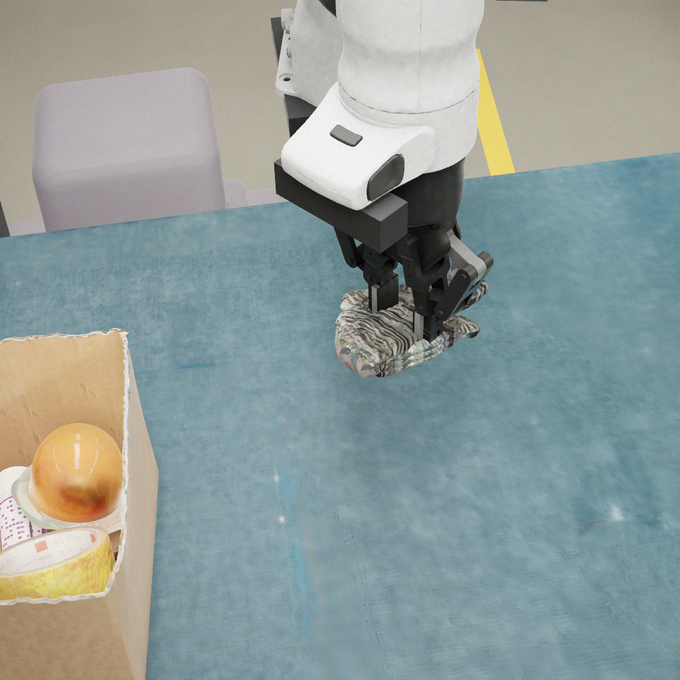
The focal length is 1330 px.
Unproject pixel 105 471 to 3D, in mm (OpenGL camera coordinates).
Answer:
(-176, -99, -1000)

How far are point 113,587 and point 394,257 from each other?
0.955 ft

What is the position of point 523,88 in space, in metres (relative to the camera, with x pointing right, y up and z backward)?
(0.381, 0.522, -2.758)

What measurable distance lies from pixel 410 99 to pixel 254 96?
6.699 feet

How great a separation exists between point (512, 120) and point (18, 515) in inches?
72.93

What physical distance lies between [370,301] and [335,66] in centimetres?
47.3

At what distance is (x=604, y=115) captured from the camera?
8.794ft

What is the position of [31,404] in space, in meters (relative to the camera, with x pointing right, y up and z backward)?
(-0.240, -0.050, -1.034)

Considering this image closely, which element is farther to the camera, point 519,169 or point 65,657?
point 519,169

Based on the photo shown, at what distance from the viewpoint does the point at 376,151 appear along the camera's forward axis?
79.3cm

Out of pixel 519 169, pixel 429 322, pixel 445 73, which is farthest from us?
pixel 519 169

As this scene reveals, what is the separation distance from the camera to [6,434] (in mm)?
1055

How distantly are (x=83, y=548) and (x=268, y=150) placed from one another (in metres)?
1.781

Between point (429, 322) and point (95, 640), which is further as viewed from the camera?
point (429, 322)

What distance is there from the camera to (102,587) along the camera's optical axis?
89.7cm

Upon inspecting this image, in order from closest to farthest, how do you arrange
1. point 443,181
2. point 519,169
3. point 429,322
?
1. point 443,181
2. point 429,322
3. point 519,169

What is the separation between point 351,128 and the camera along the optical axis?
0.807m

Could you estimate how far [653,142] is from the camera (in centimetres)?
261.0

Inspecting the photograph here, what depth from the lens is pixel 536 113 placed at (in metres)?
2.694

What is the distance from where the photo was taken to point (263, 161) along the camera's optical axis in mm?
2626

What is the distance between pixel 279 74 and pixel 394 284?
0.555 m

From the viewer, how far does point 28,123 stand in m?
2.753

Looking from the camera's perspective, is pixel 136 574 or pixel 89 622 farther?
pixel 136 574
